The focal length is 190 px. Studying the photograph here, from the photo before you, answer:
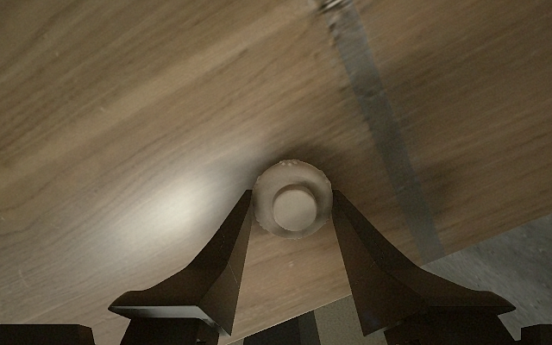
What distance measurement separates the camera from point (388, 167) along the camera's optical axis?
141 millimetres

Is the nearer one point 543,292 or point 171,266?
point 171,266

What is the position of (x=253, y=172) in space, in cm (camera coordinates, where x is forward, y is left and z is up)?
(14.2, 1.7, 0.0)

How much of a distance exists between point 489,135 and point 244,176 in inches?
7.16

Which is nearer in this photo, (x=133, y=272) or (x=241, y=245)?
(x=241, y=245)

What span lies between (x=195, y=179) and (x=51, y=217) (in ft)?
0.40

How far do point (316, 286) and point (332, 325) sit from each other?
1.49m

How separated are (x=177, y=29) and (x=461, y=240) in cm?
26.6

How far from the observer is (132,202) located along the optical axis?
5.78 inches

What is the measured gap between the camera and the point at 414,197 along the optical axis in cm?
14.6

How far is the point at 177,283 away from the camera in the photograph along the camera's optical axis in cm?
6.4

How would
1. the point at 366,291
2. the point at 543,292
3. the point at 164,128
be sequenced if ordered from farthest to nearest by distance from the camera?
the point at 543,292
the point at 164,128
the point at 366,291

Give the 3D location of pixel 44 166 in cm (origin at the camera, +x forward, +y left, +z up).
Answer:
(14.0, 17.4, 0.5)

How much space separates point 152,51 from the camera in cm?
12.4

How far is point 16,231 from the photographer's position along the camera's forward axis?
0.15 metres

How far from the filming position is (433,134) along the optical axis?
0.445 feet

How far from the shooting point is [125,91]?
5.08 inches
